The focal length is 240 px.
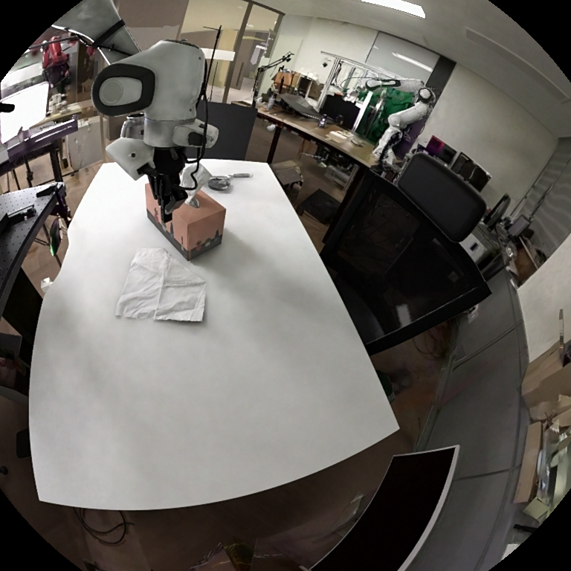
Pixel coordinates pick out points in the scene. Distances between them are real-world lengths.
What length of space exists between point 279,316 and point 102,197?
744 mm

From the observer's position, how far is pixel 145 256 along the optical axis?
0.549 metres

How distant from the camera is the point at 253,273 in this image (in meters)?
0.622

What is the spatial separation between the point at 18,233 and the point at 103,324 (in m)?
0.412

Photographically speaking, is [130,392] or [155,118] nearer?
[155,118]

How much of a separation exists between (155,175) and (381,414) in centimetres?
62.6

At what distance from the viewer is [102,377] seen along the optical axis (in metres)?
0.350

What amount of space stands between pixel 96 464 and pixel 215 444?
23.8 centimetres

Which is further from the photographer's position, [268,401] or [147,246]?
[147,246]

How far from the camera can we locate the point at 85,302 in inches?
16.66

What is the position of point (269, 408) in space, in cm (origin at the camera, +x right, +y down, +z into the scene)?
(-3.1, 23.8, 42.4)

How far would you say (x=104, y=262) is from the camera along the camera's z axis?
1.644 ft

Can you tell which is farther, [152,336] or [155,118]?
[152,336]

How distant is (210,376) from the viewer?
1.413 ft

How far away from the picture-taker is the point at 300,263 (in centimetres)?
69.8

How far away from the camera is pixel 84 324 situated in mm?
394

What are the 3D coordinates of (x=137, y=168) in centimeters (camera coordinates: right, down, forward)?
(-20.4, -16.1, 26.0)
